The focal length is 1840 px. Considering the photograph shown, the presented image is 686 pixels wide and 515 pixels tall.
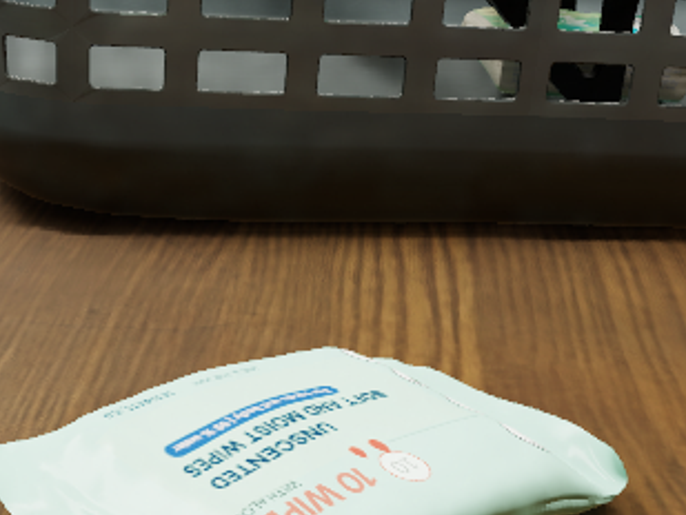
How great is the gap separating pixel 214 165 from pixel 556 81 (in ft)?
0.46

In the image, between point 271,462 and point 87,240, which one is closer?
point 271,462

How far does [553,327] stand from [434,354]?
4.5cm

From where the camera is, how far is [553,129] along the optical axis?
572 millimetres

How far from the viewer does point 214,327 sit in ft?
1.62

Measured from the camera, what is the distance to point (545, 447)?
0.41 metres

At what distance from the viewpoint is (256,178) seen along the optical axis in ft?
1.84

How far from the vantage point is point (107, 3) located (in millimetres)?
756

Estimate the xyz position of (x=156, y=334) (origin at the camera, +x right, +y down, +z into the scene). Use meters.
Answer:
(-0.049, 0.020, 0.487)

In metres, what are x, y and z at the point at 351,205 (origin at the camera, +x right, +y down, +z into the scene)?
(0.003, -0.016, 0.575)

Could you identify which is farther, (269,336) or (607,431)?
(269,336)

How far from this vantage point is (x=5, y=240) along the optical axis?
552mm

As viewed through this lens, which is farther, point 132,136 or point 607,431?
point 132,136

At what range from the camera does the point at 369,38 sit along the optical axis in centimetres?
54.8

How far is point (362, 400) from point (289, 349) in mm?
97

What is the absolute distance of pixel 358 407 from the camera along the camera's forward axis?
384mm

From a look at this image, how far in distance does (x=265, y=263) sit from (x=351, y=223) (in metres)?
0.05
